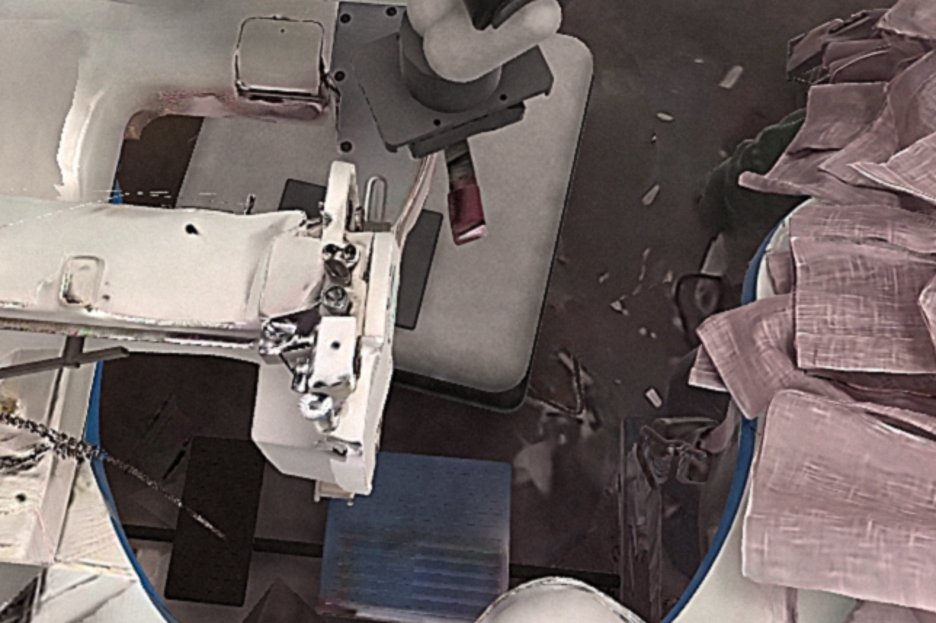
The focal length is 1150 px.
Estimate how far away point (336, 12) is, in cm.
87.0
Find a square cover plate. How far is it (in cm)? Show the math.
Location: (266, 50)
Edges: (238, 51), (322, 57)
Size in the image = sqrt((322 - 238)**2 + (57 - 51)**2) = 84 px
Actual size ~ 6.4 cm
Depth = focal length * actual size / size in the image = 1150 * 6.4 / 84 = 87.6 cm
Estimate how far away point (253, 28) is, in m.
0.868
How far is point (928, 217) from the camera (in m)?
0.722
